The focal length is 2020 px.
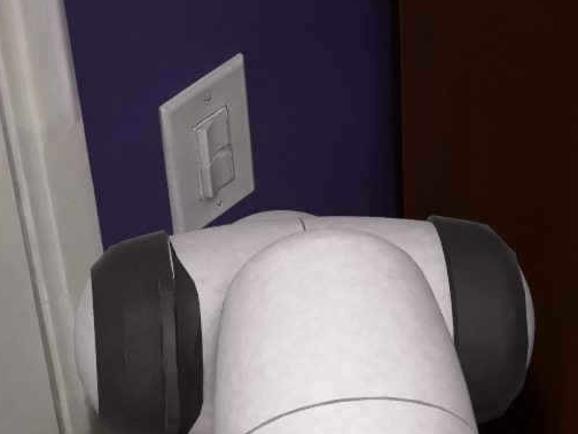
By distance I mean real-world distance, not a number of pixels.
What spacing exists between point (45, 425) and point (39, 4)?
351 mm

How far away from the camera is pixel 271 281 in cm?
84.0

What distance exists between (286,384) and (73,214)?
0.537 metres

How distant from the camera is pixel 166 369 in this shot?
896 millimetres

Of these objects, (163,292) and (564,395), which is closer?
(163,292)

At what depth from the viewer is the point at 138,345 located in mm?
909

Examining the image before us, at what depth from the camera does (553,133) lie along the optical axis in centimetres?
144.3

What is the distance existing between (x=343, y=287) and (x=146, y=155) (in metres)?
0.568

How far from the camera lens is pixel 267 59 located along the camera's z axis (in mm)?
1435

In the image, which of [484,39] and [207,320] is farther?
[484,39]

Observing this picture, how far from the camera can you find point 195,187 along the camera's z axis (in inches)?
56.12

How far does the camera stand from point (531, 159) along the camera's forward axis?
1475mm

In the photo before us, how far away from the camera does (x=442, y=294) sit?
3.057 ft

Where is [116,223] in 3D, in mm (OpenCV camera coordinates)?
(-118, 4, 1386)

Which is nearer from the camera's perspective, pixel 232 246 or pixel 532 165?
pixel 232 246

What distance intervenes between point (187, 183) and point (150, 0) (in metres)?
0.158

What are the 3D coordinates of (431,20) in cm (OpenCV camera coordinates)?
(10.4, -14.3, 147.1)
